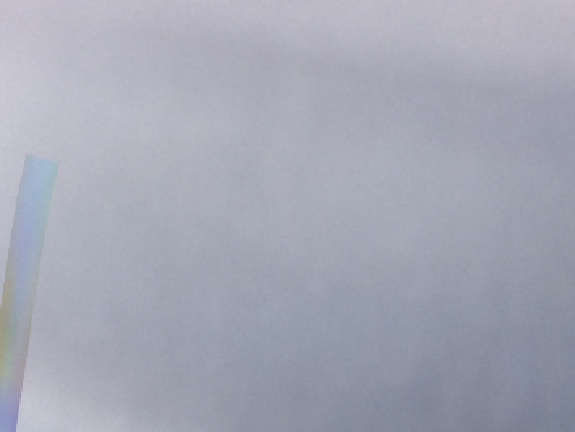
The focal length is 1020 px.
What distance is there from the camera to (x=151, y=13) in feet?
0.474

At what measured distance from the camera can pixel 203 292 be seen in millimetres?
140

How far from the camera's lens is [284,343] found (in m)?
0.140

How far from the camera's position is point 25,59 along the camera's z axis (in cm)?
15.5

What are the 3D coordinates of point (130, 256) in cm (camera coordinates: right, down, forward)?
(-2.2, 0.6, 14.3)

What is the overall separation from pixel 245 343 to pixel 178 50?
0.137 ft

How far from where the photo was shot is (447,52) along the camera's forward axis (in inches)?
5.51

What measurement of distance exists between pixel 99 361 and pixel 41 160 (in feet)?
0.102

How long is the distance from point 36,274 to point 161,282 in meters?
0.021

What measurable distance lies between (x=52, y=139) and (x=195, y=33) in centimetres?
2.8

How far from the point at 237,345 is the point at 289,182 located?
0.024 meters

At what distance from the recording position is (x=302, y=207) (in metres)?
0.138

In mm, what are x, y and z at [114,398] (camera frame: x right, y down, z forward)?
(-25, 26, 145)

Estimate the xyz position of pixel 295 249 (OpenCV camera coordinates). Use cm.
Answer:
(0.1, 0.5, 13.8)

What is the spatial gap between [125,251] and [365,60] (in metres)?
0.043

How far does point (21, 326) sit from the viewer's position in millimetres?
152

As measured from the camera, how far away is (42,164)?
15.0 centimetres

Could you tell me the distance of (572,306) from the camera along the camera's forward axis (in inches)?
5.79
